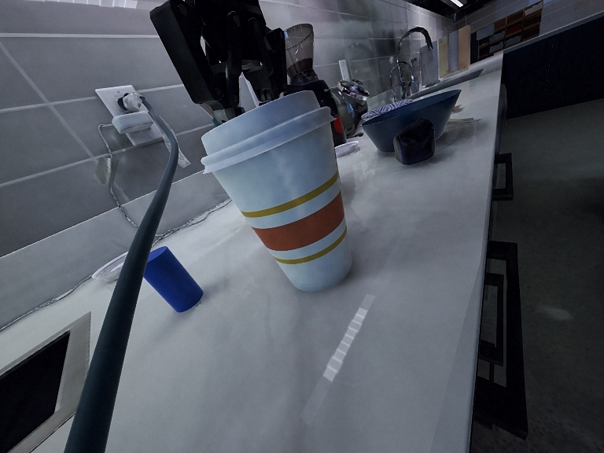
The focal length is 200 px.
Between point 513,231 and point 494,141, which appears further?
point 513,231

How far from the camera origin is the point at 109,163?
404mm

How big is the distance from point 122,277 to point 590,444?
114.1cm

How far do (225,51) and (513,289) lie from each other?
368 millimetres

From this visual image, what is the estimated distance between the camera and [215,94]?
163 mm

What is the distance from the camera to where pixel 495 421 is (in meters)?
0.146

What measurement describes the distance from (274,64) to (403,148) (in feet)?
0.691

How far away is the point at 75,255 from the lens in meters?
0.391

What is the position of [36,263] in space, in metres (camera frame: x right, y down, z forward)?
(-0.478, 0.066, 0.357)

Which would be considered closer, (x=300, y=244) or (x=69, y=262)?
(x=300, y=244)

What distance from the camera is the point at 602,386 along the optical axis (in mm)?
620

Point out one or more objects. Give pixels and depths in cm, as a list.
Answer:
- white lid (291, 118): 9.7 cm
- dark teal cable (84, 421): 5.5 cm
- blue cylinder (178, 295): 18.7 cm

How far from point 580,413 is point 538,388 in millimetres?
84

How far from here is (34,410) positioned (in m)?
0.230

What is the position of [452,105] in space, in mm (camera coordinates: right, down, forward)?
(256, -206, 338)

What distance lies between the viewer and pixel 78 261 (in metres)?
0.393

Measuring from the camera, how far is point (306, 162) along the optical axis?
10.6 cm
